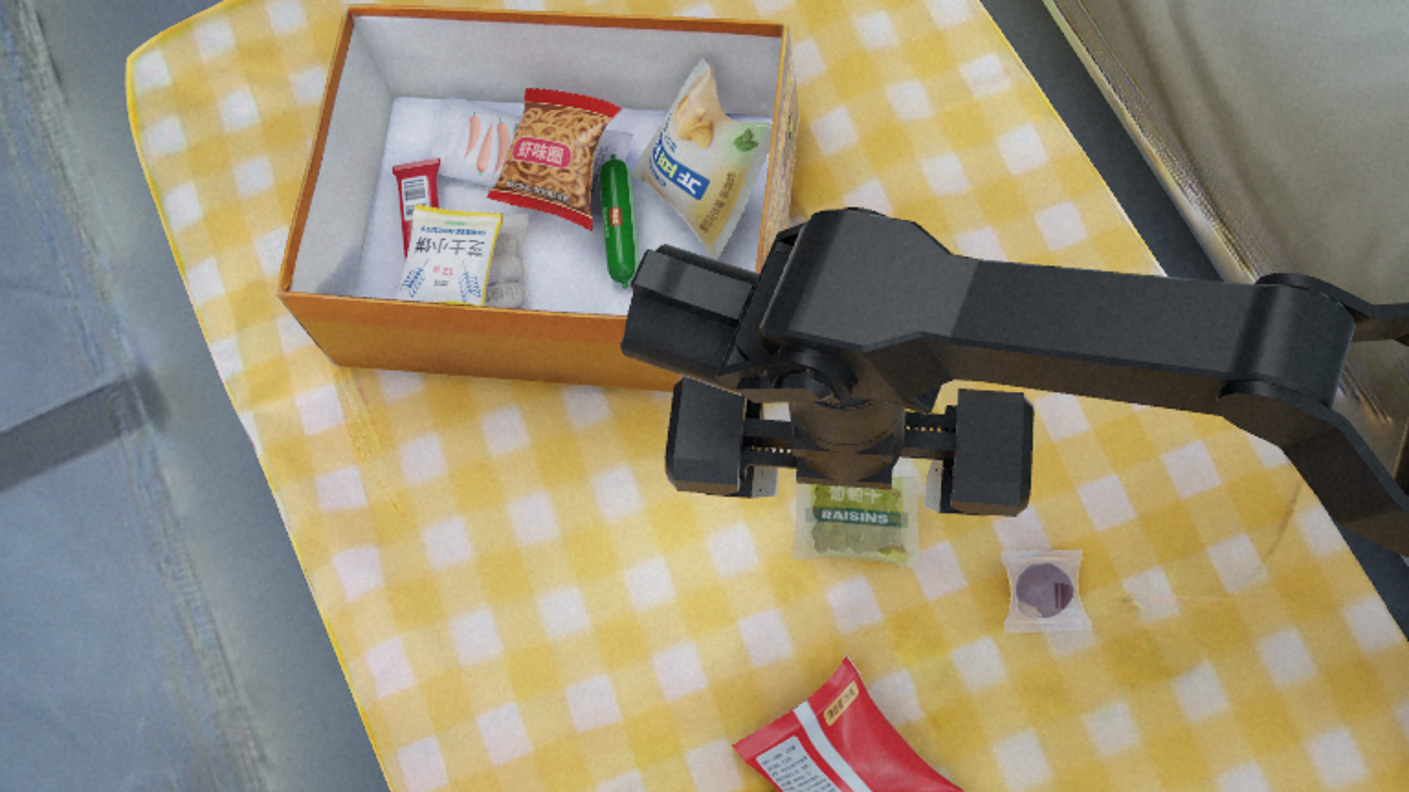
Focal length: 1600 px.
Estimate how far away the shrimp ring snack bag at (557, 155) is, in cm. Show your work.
Actual size ≈ 7.9 cm
Edge pixels: (540, 210), (578, 95)
Size in the image = √((578 - 540)² + (210 - 95)²) = 121 px
Depth = focal length · actual size / size in the image = 1600 · 7.9 / 121 = 104.5 cm
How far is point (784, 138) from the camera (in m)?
0.99
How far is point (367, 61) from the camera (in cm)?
105.5
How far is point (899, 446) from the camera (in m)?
0.80
